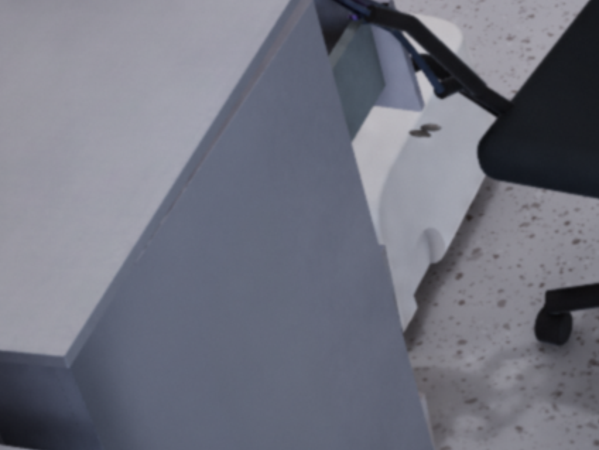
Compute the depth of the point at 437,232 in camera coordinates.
2.97 m
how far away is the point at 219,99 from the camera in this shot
1.99 m
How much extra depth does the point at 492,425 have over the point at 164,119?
0.76 m
